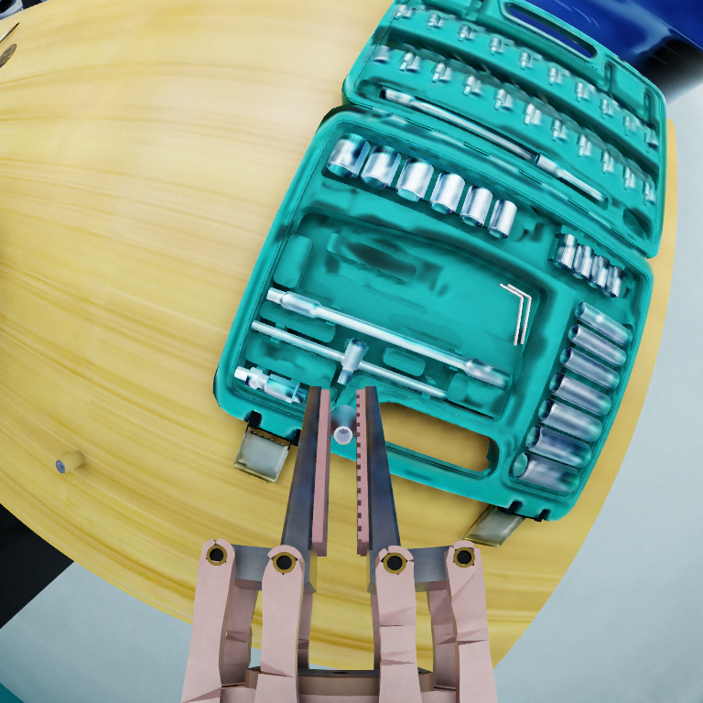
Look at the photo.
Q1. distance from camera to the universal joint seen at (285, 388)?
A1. About 7.4 inches.

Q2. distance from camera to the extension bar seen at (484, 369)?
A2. About 7.4 inches.

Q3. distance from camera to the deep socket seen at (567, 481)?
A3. About 7.5 inches.

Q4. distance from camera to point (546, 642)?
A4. About 44.0 inches.

